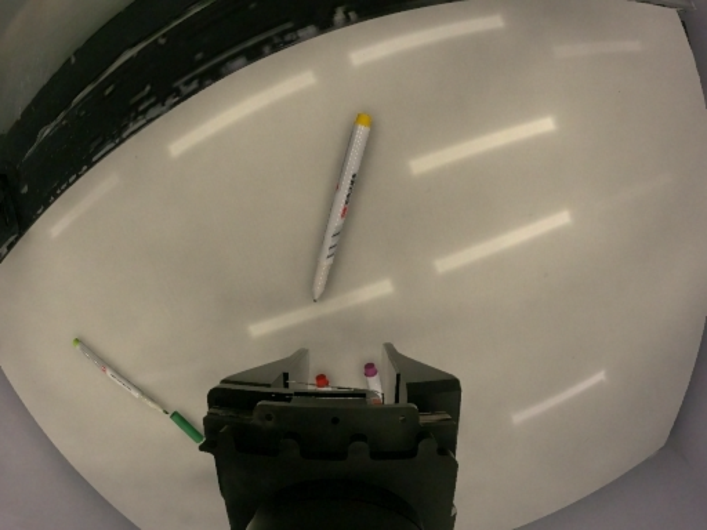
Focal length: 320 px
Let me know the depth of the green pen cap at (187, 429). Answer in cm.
26.4 centimetres.

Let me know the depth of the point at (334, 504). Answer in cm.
6.5 centimetres.

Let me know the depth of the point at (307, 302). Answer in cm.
22.8 centimetres.

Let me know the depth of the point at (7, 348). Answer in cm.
27.0 centimetres.

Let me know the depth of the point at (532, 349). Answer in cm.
24.0 centimetres.

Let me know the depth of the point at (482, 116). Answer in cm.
18.6 centimetres.

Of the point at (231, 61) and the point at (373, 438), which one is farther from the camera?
The point at (231, 61).

